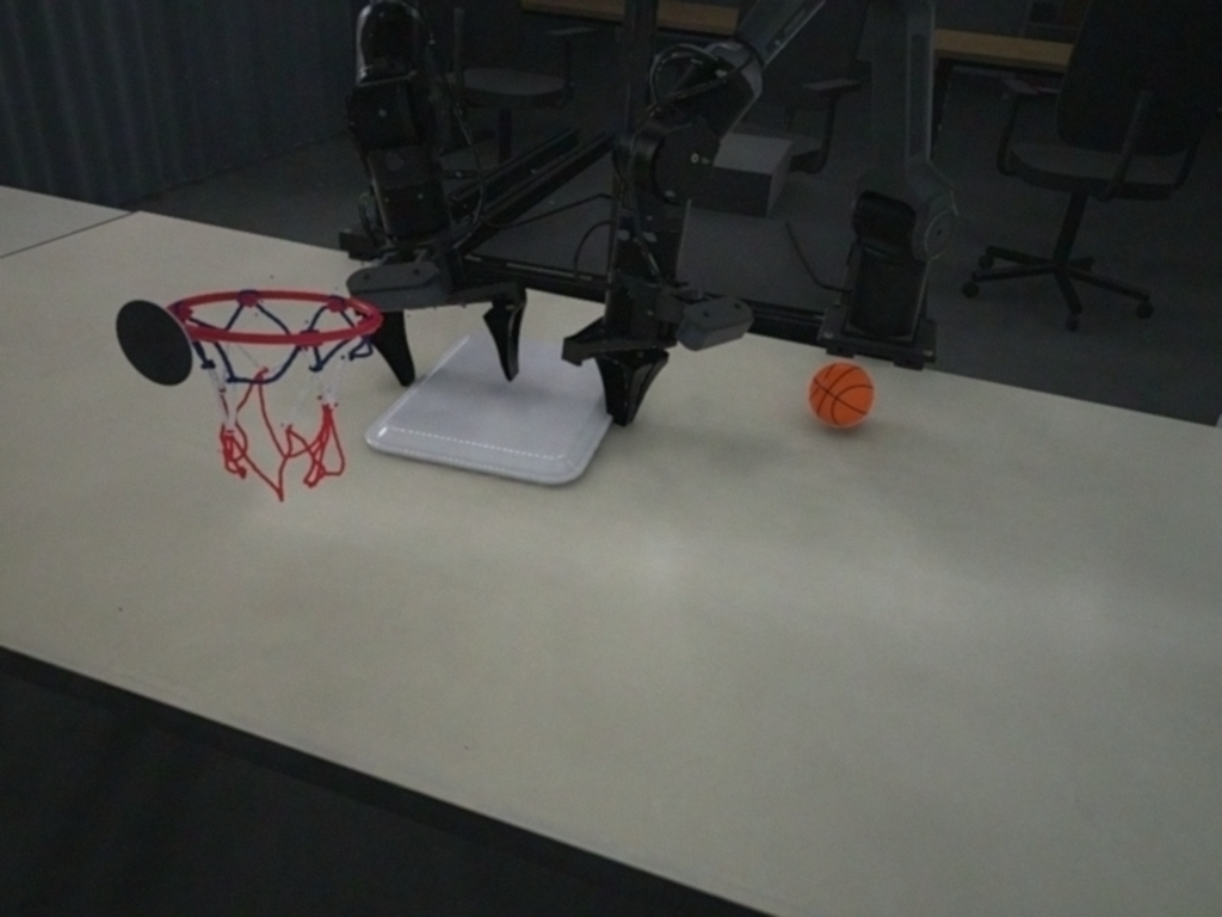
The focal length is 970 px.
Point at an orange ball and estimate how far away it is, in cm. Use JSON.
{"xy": [850, 383], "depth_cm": 87.2}
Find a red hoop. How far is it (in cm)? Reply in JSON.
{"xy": [139, 330], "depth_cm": 43.0}
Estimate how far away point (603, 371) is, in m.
0.862
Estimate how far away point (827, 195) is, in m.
1.673
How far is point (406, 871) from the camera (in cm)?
132.3
